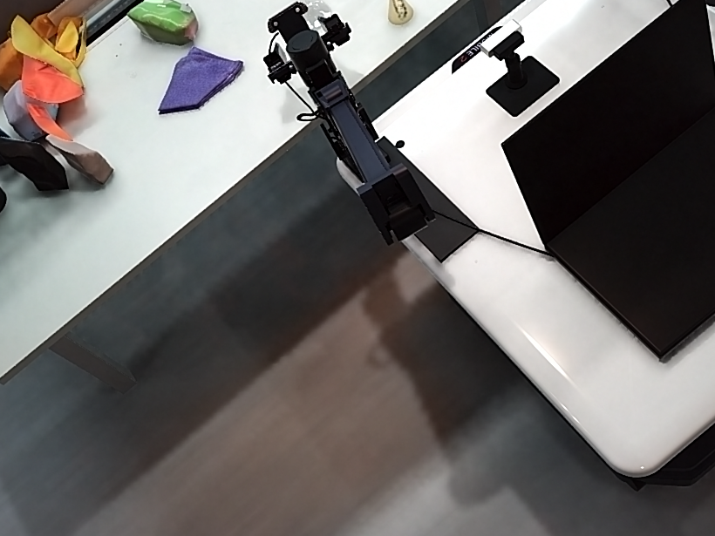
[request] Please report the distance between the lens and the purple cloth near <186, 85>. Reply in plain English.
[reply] The distance from the camera to the purple cloth near <186, 85> is 6.0 ft.
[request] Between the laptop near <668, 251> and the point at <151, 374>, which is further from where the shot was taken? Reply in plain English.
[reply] Seen from the camera, of the point at <151, 374> and the laptop near <668, 251> the further one is the point at <151, 374>.
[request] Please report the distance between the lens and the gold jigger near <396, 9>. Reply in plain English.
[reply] The camera's distance to the gold jigger near <396, 9> comes out to 5.7 ft.
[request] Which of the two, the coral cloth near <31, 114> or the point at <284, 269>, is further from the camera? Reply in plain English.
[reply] Comparing the coral cloth near <31, 114> with the point at <284, 269>, the object at greater depth is the point at <284, 269>.
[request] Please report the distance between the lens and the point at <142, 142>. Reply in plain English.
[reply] In camera coordinates, the point at <142, 142> has a depth of 6.0 ft.
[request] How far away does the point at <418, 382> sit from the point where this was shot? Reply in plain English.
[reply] The camera's distance to the point at <418, 382> comes out to 7.4 ft.
